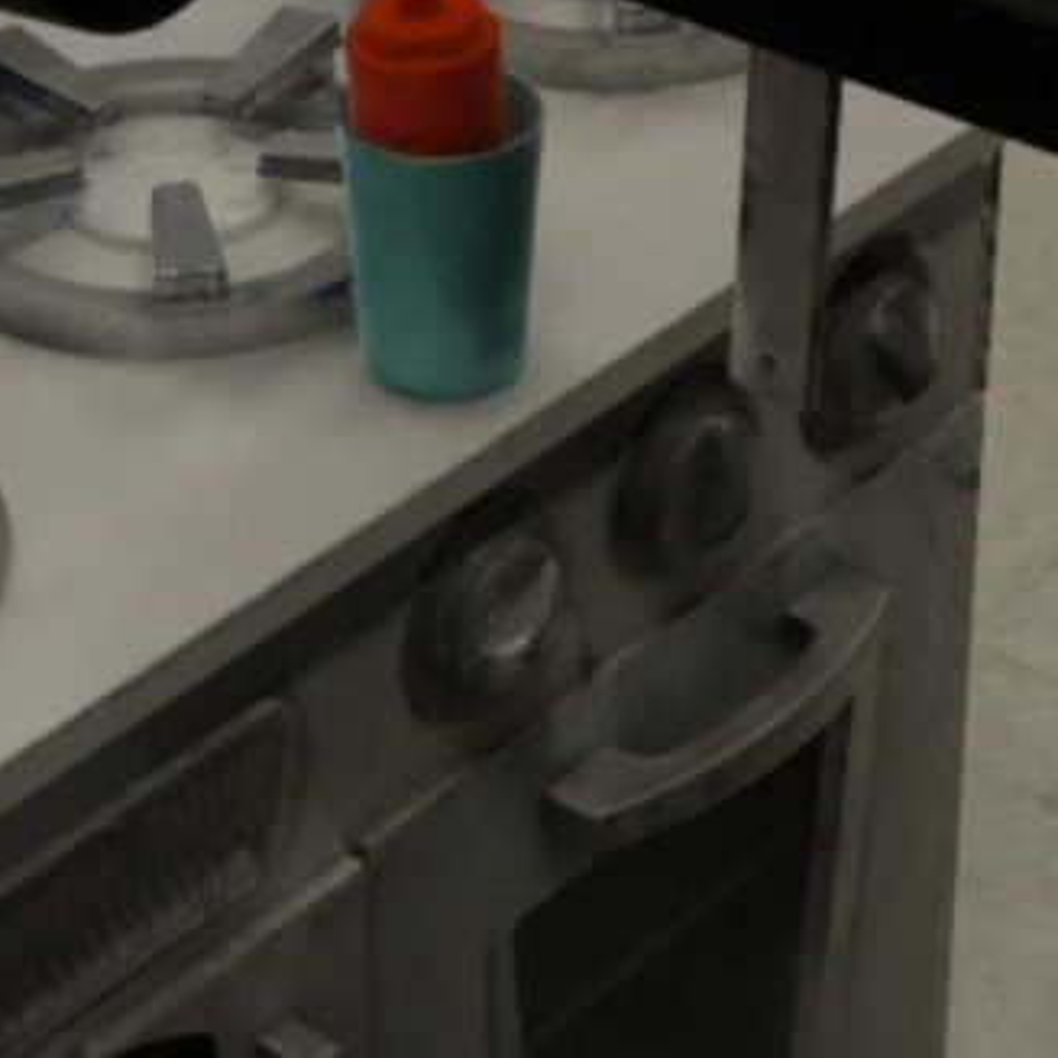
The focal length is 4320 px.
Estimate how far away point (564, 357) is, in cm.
100.6
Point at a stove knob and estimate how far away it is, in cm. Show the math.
Pixel: (690, 483)
Opposite edges: (674, 559), (724, 408)
Span in the image = sqrt((724 - 674)**2 + (559 - 408)**2) = 159 px
Physical span ~ 3.9 cm
Distance from the camera = focal length * physical span / span in the image = 4320 * 3.9 / 159 = 106.0 cm
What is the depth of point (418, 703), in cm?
99.9
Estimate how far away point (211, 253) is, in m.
1.00
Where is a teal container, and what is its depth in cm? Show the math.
Pixel: (451, 241)
Opposite edges: (349, 249), (533, 230)
Span in the image = sqrt((533 - 349)**2 + (249 - 230)**2) = 185 px
Physical span ~ 4.2 cm
Distance from the camera = focal length * physical span / span in the image = 4320 * 4.2 / 185 = 98.1 cm
